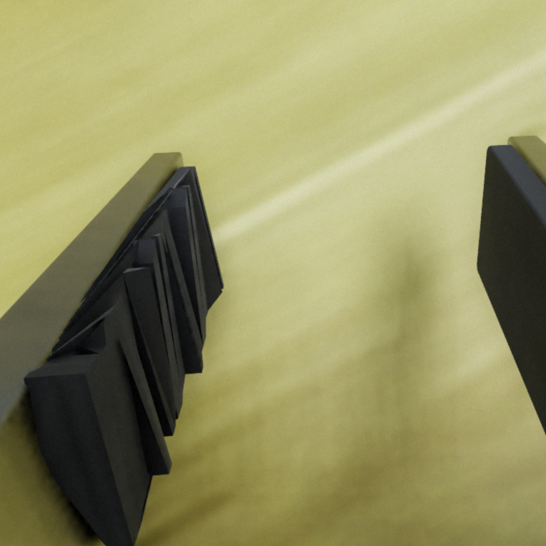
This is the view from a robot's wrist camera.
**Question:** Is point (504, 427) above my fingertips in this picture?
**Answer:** No.

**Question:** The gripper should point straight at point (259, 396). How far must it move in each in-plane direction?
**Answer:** 1.6 centimetres to the left / 4.5 centimetres down.

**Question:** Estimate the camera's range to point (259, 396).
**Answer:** 12.1 centimetres.

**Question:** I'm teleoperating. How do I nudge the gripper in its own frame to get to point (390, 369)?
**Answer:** 1.0 centimetres to the right / 4.0 centimetres down / 1.6 centimetres forward.

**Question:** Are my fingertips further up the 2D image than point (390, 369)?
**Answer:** Yes.

